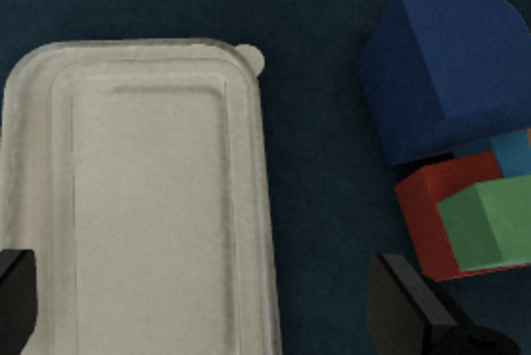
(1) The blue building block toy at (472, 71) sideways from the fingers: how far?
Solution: 11.2 cm right
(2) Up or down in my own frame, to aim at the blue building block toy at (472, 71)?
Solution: up
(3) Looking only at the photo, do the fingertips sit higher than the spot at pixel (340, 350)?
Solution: yes
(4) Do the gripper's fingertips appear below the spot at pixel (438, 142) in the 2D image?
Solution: yes
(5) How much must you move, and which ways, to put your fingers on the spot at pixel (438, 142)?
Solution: 10.7 cm right, 1.1 cm up, 11.7 cm forward
